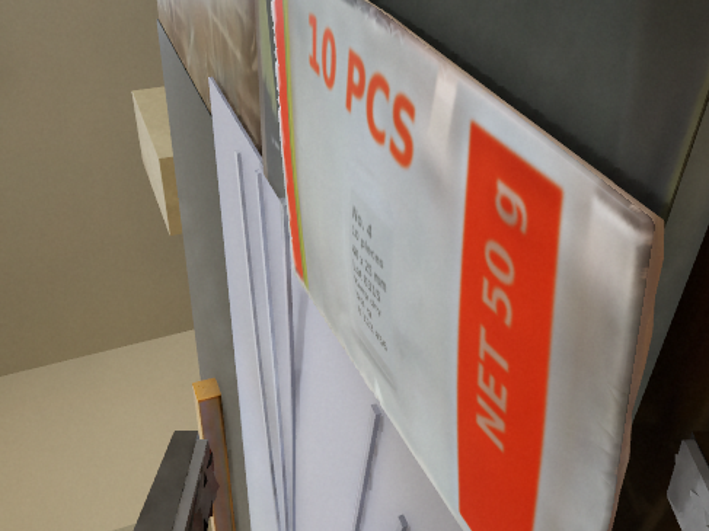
In this image, how far are the gripper's fingertips from the thin white strip at (264, 237)? Measure in centimeters.

~30 cm.

So if I just push forward from here, do I pass within 2 cm of the point at (363, 316)? Yes or no?

No.

If I wanted my jaws lined up with the point at (569, 159), how far would I slide sideways? Measure in centimeters.

2 cm right.

Range to the point at (363, 316)? Measure in centimeters.

~25 cm.

gripper pushed 31 cm where it points... still short of the point at (383, 479)? Yes or no?

No.

